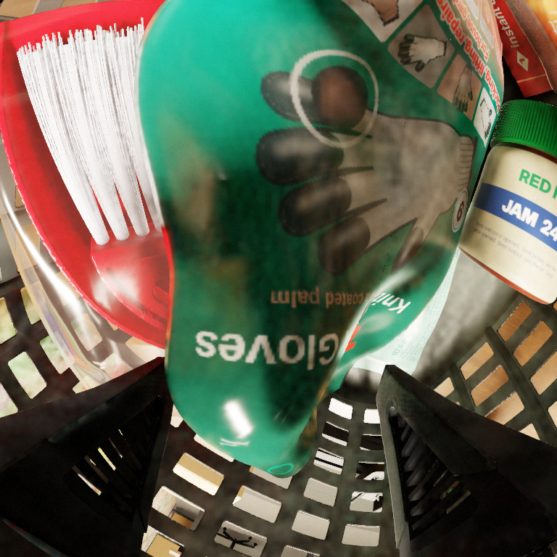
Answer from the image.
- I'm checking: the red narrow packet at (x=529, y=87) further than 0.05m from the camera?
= Yep
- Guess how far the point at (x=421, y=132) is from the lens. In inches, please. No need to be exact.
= 3
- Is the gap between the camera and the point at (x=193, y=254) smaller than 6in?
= Yep
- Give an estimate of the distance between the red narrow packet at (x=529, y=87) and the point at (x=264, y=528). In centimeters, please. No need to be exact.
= 29
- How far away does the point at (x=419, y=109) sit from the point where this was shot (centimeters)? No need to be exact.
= 7
